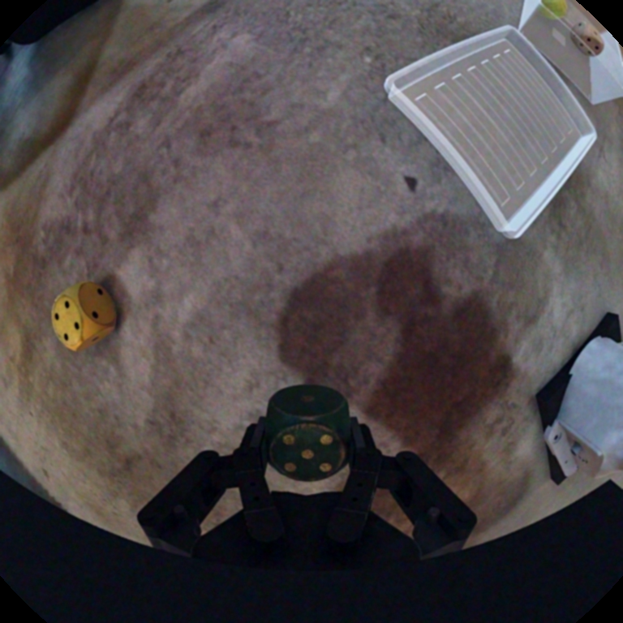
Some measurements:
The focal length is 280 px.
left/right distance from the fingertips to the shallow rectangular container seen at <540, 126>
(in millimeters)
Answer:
260 right
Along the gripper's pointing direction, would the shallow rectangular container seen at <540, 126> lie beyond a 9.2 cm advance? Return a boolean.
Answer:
False
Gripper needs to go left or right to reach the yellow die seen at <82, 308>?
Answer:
left
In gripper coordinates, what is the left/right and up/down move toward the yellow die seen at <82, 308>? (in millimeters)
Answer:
188 left; 78 up
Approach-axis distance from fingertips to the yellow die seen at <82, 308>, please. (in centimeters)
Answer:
2.1
